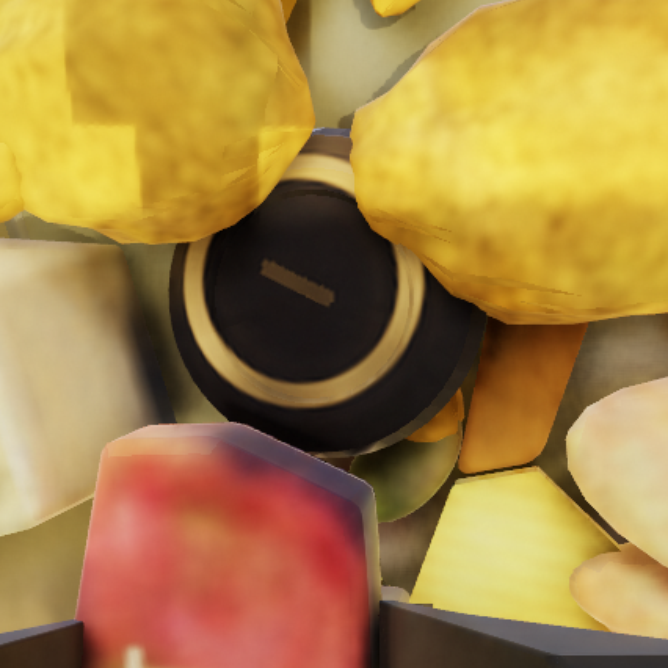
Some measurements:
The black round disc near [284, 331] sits 5.9 cm from the gripper's fingertips.
